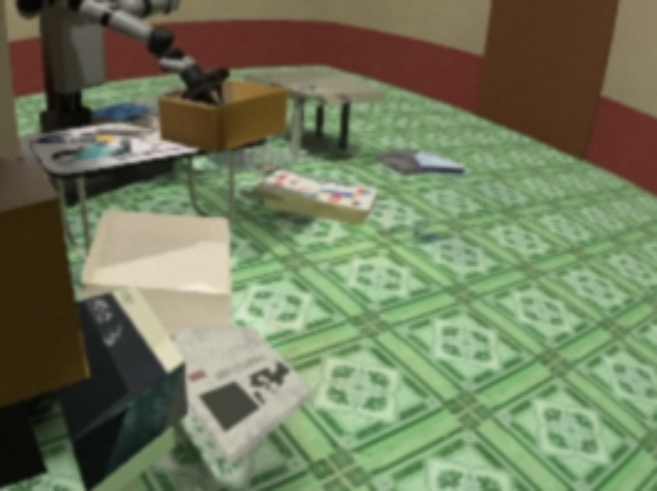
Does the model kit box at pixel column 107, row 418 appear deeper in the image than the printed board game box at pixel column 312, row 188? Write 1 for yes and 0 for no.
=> 0
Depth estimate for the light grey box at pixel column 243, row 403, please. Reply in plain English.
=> Looks like 97.2 cm.
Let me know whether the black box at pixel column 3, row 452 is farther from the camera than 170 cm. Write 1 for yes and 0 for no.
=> 0
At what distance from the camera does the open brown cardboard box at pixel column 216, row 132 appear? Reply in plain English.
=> The depth is 130.0 cm.
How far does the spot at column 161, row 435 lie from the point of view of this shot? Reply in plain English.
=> Depth: 84.6 cm.
